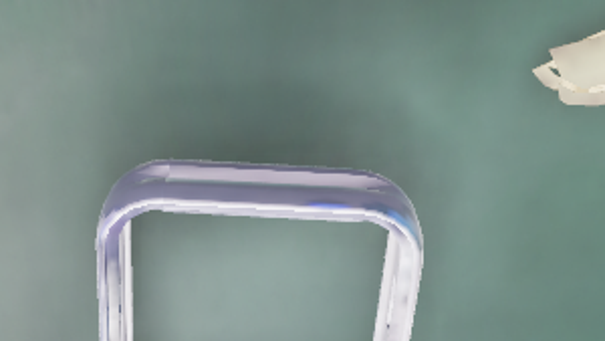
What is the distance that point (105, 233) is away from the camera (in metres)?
0.11

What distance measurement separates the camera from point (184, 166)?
113mm

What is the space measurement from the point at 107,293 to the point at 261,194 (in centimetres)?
2.5

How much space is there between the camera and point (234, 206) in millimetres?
108

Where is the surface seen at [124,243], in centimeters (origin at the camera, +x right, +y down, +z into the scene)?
(-2.5, 1.0, 12.1)

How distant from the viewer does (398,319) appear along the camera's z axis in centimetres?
11.9

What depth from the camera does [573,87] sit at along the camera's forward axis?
0.11 meters

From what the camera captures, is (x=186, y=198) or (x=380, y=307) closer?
(x=186, y=198)

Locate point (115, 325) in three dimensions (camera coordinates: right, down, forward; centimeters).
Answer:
(-2.5, 2.1, 11.8)

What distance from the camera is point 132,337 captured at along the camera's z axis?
5.16 inches

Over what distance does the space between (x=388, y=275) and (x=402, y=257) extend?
0.48 inches

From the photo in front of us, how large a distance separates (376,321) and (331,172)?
28 millimetres

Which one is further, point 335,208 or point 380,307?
point 380,307

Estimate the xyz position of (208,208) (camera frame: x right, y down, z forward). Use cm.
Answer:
(-1.2, 0.5, 10.9)

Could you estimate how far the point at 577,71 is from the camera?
0.11m

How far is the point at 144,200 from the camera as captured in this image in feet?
0.35

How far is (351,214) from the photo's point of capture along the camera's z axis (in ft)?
0.36
